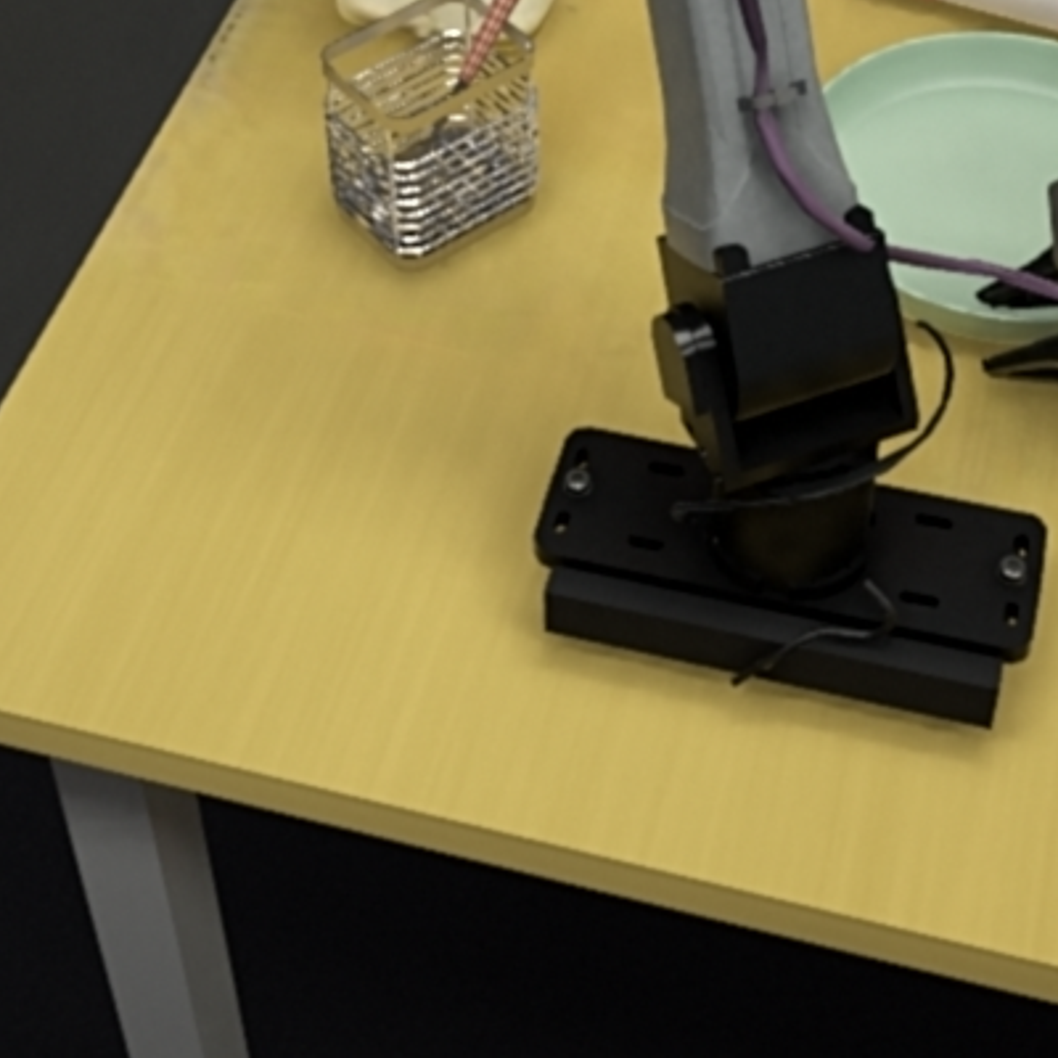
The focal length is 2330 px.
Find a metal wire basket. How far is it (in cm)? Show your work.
Position in the image: (474, 207)
Endpoints: (328, 135), (536, 123)
Size in the image = √((536 − 328)² + (135 − 123)²) = 208 px
True size ≈ 10.1 cm
Distance = focal length × true size ÷ size in the image = 2330 × 10.1 ÷ 208 = 113.1 cm
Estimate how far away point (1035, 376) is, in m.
1.039
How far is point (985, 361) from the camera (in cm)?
104.2
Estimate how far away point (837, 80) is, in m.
1.171
